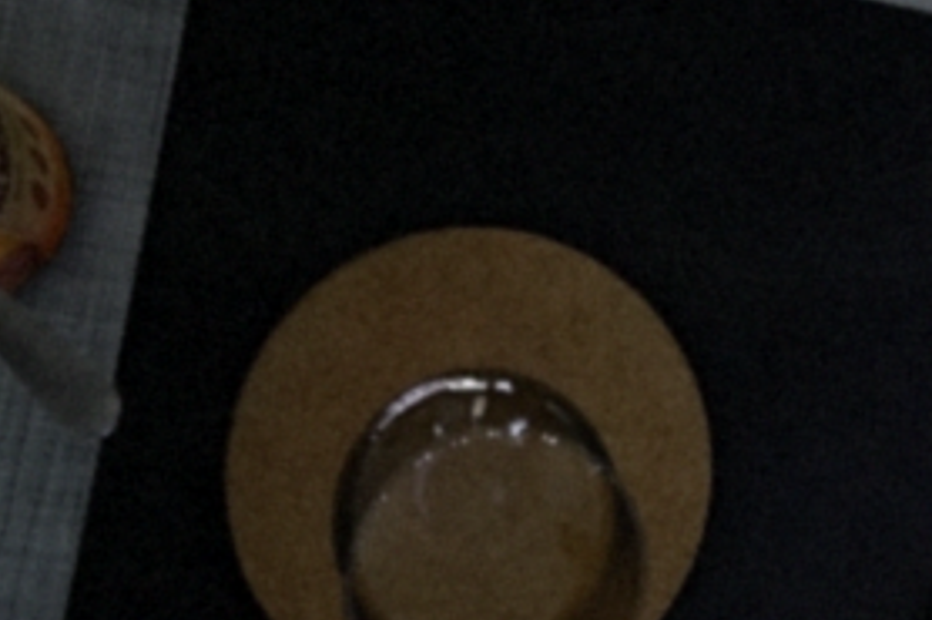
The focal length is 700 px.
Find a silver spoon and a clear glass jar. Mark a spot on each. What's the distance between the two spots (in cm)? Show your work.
Silver spoon: at (65, 370), depth ≈ 15.5 cm
Clear glass jar: at (477, 568), depth ≈ 25.3 cm
Offset in the image plane ≈ 11.3 cm
Depth offset = 25.3 - 15.5 = 9.8 cm
Total distance = √(offset in the image plane² + depth offset²) = √(11.3² + 9.8²) = 15.0 cm
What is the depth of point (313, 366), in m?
0.256
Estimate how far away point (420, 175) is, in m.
0.273
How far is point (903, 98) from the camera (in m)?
0.304
